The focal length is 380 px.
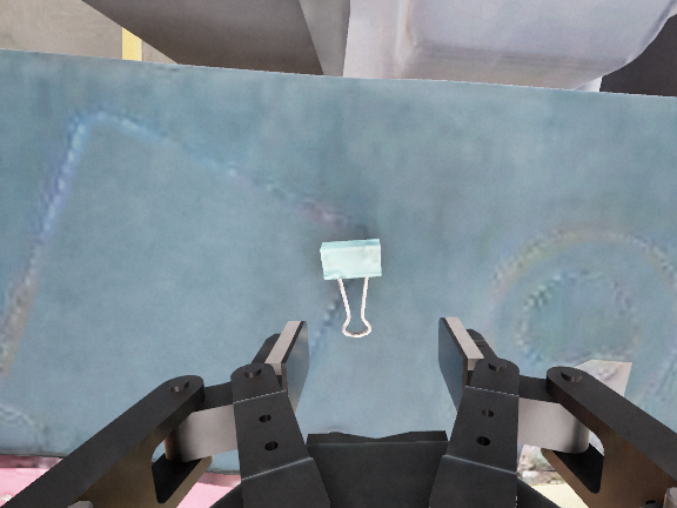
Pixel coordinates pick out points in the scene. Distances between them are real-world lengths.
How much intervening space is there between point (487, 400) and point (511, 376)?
0.02 m

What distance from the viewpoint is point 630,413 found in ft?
0.27

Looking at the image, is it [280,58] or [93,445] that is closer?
[93,445]

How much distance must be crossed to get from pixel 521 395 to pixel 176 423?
8.9 cm

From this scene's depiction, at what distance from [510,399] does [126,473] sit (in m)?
0.08

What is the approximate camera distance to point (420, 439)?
0.08 m

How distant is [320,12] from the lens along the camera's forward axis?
0.26 meters

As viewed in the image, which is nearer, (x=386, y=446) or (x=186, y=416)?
(x=386, y=446)

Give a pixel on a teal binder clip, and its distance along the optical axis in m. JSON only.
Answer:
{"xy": [356, 255], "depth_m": 0.195}

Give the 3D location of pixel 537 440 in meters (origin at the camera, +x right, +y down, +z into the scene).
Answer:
(0.054, 0.051, 0.098)

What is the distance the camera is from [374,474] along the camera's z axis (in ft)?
0.23

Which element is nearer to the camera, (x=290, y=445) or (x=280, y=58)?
(x=290, y=445)

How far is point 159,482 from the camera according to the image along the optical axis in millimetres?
99

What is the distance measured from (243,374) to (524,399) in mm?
78

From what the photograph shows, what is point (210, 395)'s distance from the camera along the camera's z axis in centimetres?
11.0

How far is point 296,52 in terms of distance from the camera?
0.903ft

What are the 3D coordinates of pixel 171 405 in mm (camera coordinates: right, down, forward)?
(-41, 38, 98)

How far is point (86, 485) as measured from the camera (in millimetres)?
74
